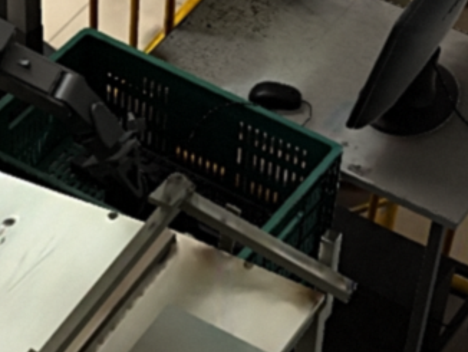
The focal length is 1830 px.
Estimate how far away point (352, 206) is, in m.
5.122
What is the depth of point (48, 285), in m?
3.059
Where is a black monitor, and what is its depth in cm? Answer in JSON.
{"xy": [406, 102], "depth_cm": 358.3}
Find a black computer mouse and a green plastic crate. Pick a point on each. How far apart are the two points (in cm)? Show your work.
Black computer mouse: pixel (284, 99), depth ≈ 358.1 cm
Green plastic crate: pixel (183, 115), depth ≈ 358.5 cm
Difference across the image ≈ 20.1 cm
Depth difference = 358.5 − 358.1 = 0.4 cm
Straight-line distance = √(difference across the image² + depth difference²) = √(20.1² + 0.4²) = 20.1 cm
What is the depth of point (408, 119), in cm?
355.7
